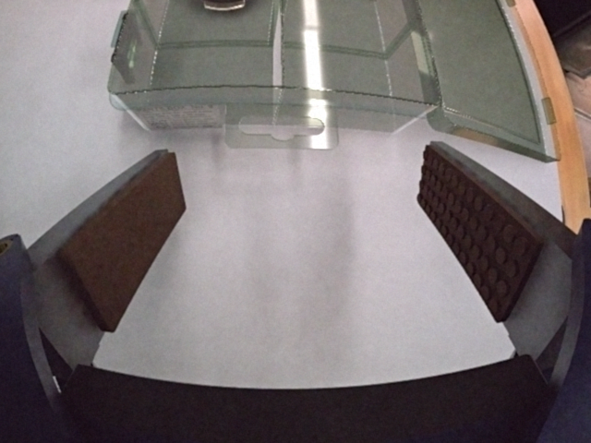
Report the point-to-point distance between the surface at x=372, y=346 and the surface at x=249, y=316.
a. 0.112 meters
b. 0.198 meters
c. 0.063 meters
c

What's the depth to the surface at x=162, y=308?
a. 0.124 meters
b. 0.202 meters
a

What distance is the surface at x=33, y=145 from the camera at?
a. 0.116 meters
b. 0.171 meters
a

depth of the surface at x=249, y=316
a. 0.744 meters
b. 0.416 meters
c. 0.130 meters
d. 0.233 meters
c

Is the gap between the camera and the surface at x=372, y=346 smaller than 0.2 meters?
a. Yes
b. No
a

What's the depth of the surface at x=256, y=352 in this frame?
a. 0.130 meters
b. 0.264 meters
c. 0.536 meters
a

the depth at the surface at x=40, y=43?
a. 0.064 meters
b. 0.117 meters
b

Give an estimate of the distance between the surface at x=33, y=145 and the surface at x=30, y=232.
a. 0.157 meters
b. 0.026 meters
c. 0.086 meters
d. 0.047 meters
d

